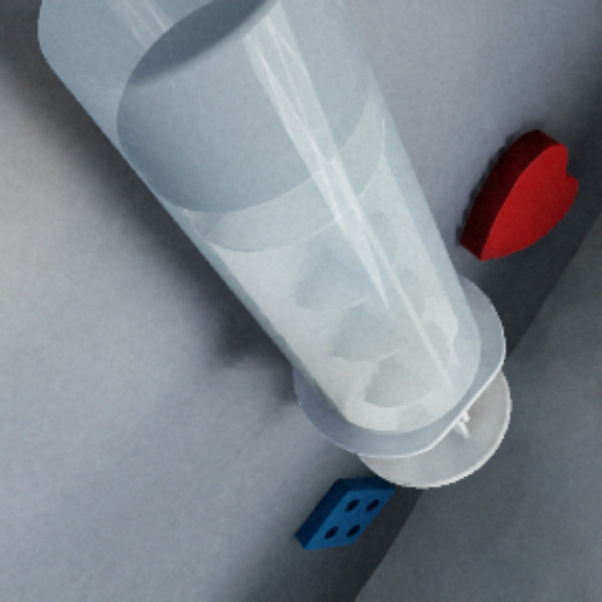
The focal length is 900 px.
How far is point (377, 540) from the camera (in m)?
0.565
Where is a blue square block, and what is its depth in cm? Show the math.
Location: (348, 500)
Endpoints: (315, 549), (373, 476)
Apparent span = √((373 − 315)² + (549 − 476)²) = 93 px
Physical span ≈ 5.1 cm
Distance = focal length × physical span ÷ apparent span = 900 × 5.1 ÷ 93 = 49.4 cm
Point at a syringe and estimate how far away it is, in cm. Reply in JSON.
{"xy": [425, 387], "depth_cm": 31.0}
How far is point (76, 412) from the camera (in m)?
0.329
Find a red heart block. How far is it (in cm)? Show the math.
Location: (525, 180)
Endpoints: (475, 257), (564, 146)
Apparent span = √((564 − 475)² + (257 − 146)²) = 142 px
Physical span ≈ 5.9 cm
Distance = focal length × physical span ÷ apparent span = 900 × 5.9 ÷ 142 = 37.4 cm
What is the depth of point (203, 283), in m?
0.325
